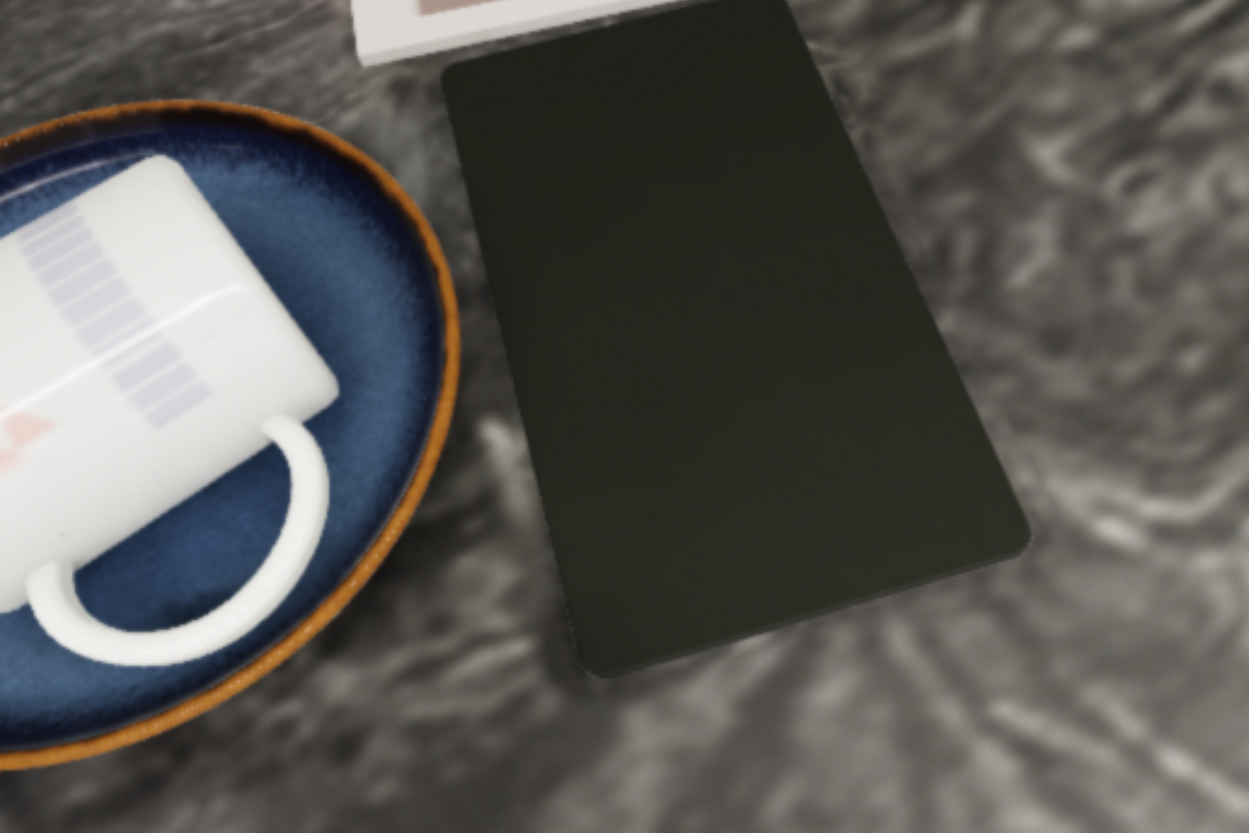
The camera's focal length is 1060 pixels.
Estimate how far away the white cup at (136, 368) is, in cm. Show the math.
Real size ≈ 12.6 cm
Edges: (136, 164), (136, 665)
Size in pixels = 665 - 164 = 501 px
Depth = focal length * real size / size in pixels = 1060 * 12.6 / 501 = 26.7 cm
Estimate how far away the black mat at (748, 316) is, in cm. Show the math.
Real size ≈ 13.5 cm
Edges: (511, 376), (914, 275)
Size in pixels = sqrt((914 - 511)^2 + (376 - 275)^2) = 415 px
Depth = focal length * real size / size in pixels = 1060 * 13.5 / 415 = 34.5 cm
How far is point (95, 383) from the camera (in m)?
0.253
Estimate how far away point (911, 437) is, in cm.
32.0
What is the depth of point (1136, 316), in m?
0.341
